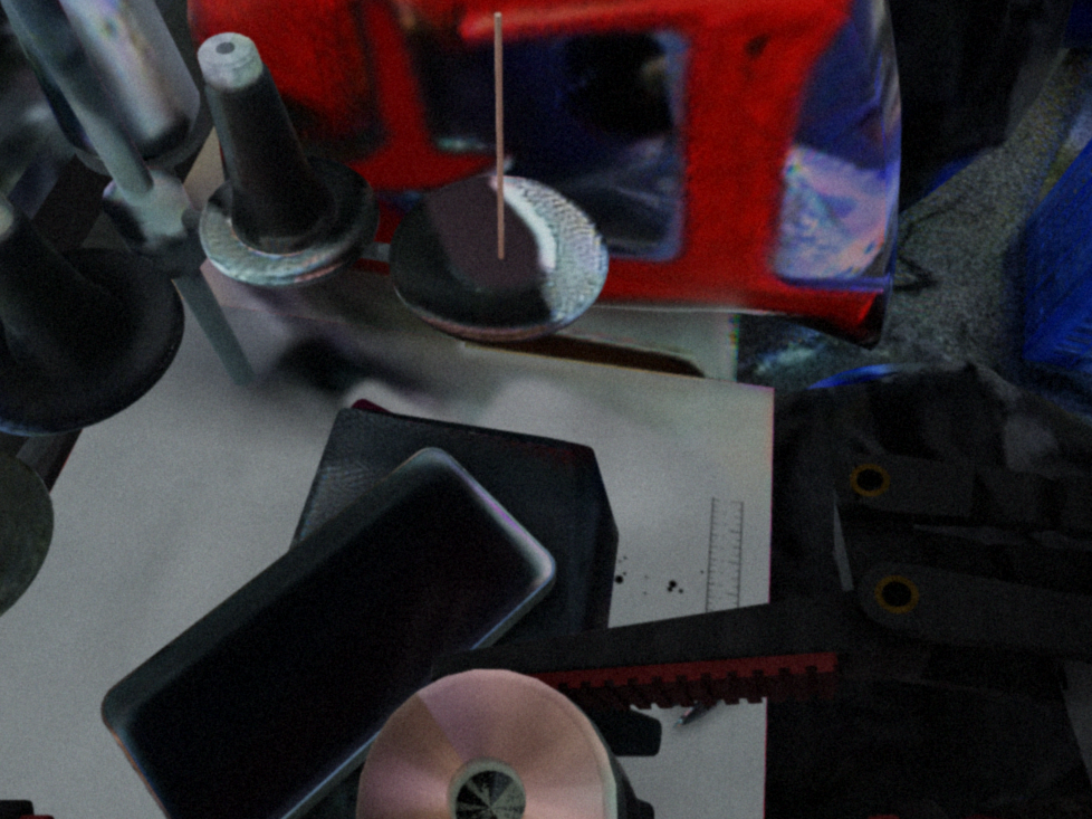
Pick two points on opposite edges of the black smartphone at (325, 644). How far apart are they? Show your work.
Actual size ≈ 16.2 cm
Edges: (154, 800), (490, 495)
Size in the image = sqrt((490 - 154)^2 + (800 - 495)^2) = 454 px
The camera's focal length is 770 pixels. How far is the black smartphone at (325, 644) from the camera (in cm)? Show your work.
Distance = focal length * actual size / size in the image = 770 * 16.2 / 454 = 27.5 cm
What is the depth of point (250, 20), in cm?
49.0
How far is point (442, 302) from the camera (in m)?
0.434
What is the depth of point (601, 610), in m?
0.334
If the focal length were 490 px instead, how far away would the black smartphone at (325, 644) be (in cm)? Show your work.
Distance = focal length * actual size / size in the image = 490 * 16.2 / 454 = 17.5 cm
